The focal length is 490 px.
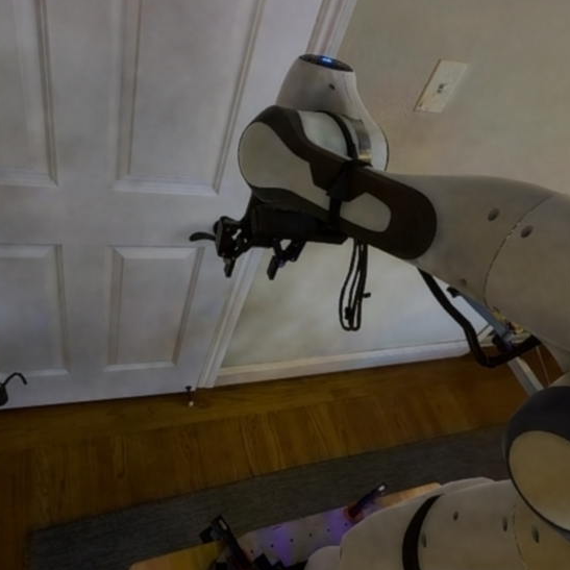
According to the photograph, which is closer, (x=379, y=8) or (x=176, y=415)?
(x=379, y=8)

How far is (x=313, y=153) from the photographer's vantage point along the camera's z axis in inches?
18.39

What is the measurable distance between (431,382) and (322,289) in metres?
0.982

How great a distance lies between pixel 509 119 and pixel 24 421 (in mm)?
1785

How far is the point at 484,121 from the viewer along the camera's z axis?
1.277 meters

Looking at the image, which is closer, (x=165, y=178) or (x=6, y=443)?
(x=165, y=178)

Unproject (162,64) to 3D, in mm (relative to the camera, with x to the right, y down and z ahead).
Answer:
(-224, -401, 891)

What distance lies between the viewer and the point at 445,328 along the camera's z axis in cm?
222.2

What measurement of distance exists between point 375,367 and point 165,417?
39.29 inches

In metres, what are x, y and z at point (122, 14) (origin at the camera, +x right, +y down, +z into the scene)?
(-0.272, -0.453, 0.821)

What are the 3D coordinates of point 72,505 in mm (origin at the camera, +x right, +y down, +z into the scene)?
(-688, 715, 1544)

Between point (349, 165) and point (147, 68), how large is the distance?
617 mm

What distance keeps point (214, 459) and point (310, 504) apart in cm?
38.9

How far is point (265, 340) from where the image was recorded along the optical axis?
1.820m

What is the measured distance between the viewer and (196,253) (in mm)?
1320

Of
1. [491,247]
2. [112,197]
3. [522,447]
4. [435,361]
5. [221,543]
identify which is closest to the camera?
[522,447]

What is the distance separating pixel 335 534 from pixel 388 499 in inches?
5.98

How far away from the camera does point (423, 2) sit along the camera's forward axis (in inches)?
38.38

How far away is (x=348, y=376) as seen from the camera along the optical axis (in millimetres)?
2205

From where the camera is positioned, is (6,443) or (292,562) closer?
(292,562)

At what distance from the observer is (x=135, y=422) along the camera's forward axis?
178.2 cm

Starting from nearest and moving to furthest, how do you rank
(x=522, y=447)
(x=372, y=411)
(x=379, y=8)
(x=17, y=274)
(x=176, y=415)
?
1. (x=522, y=447)
2. (x=379, y=8)
3. (x=17, y=274)
4. (x=176, y=415)
5. (x=372, y=411)

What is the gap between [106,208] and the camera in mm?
1110
